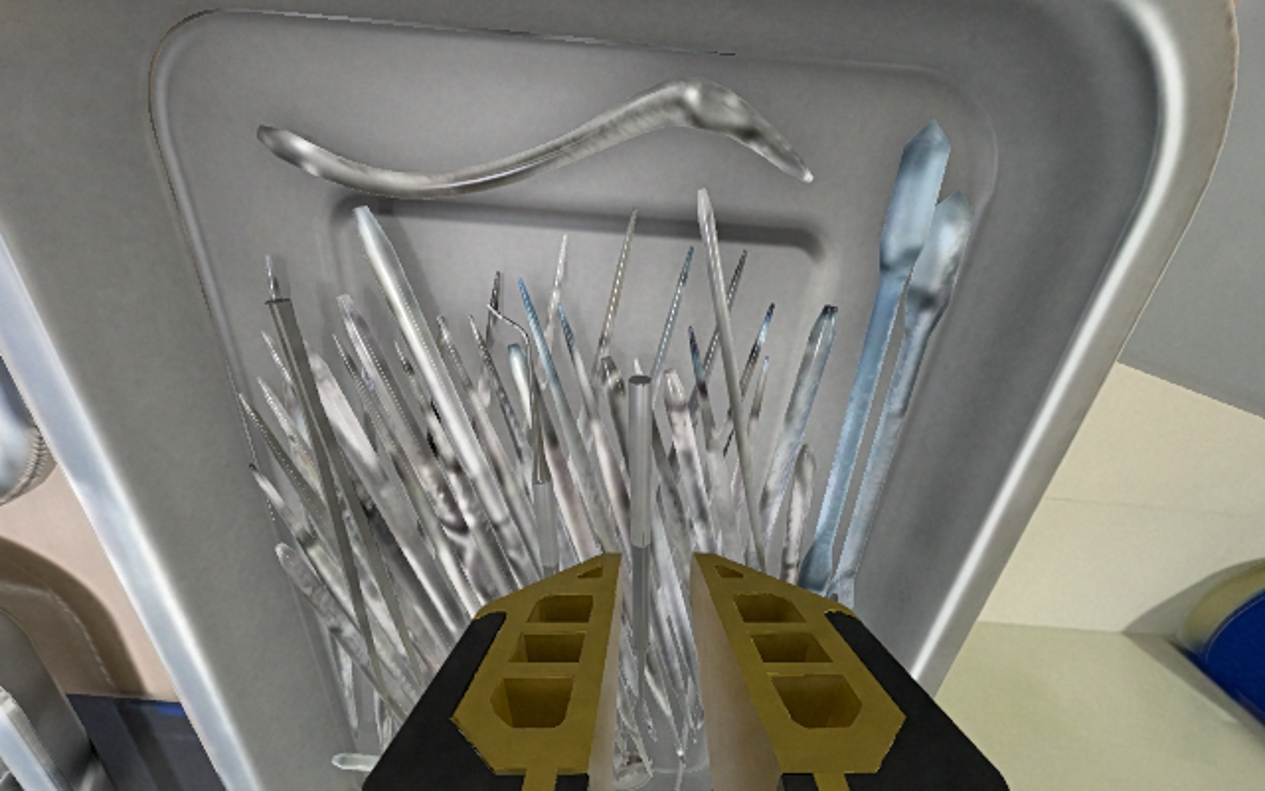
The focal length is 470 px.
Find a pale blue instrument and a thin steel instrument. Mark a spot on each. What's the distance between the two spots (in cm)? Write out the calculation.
Pale blue instrument: pixel (929, 299), depth ≈ 10.6 cm
Thin steel instrument: pixel (420, 503), depth ≈ 12.6 cm
Gap in the image plane ≈ 13.4 cm
Depth gap = 12.6 - 10.6 = 2.0 cm
Straight-line distance = sqrt(gap in the image plane^2 + depth gap^2) = sqrt(13.4^2 + 2.0^2) = 13.5 cm
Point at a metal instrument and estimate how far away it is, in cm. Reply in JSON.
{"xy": [793, 521], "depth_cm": 13.6}
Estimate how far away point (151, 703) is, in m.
0.179
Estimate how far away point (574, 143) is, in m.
0.096
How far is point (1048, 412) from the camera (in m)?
0.098
